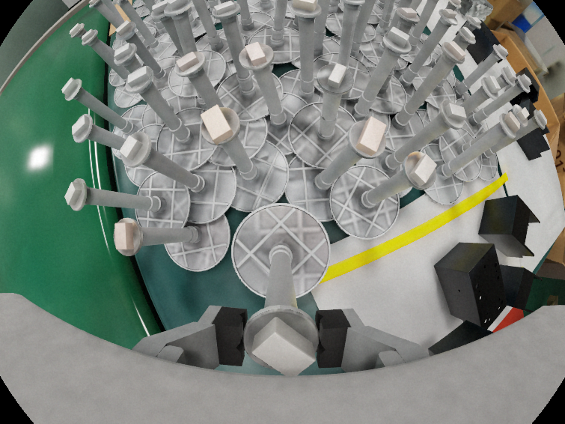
Of the spot at pixel (254,114) and the gray stand near (263,246), the more distant from the viewpoint is the spot at pixel (254,114).
From the lens, the black cover near (509,232) is about 0.201 metres away.
Of the spot at pixel (185,216) and the spot at pixel (426,165), the lower depth value goes to the spot at pixel (426,165).
